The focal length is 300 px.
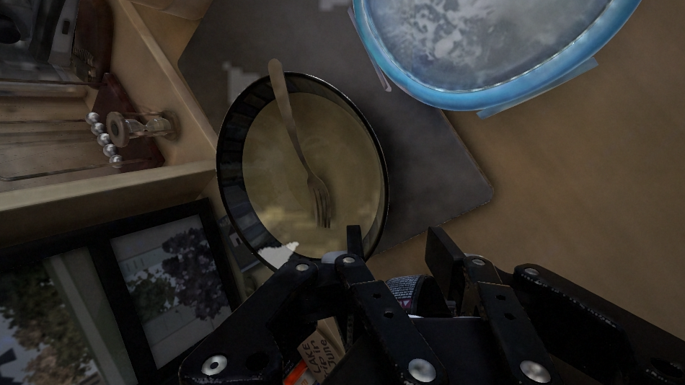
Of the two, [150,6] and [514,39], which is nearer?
[514,39]

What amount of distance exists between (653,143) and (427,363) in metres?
0.256

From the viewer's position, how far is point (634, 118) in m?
0.212

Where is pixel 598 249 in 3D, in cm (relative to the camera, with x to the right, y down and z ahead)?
(20.5, 4.5, 24.1)

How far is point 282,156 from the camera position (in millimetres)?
344

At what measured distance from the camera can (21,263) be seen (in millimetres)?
275

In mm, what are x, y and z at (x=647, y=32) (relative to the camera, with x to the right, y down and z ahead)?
(205, -107, 199)

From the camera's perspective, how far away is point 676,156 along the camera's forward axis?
0.207 m

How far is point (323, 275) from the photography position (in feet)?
0.394

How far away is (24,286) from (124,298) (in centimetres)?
8.4

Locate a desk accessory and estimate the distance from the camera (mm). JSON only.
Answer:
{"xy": [132, 155], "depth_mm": 499}

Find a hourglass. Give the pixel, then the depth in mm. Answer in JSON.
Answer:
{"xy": [117, 123], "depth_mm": 382}

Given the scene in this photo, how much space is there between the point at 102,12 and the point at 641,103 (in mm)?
656

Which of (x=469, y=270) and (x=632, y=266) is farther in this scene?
(x=632, y=266)

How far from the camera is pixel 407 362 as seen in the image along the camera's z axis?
2.71 inches

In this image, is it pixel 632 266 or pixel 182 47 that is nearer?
pixel 632 266

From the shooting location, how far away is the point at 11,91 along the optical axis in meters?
0.470

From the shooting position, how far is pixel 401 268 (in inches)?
13.11

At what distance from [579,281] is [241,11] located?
43.0 centimetres

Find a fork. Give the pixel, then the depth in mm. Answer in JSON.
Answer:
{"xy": [284, 95], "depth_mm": 259}
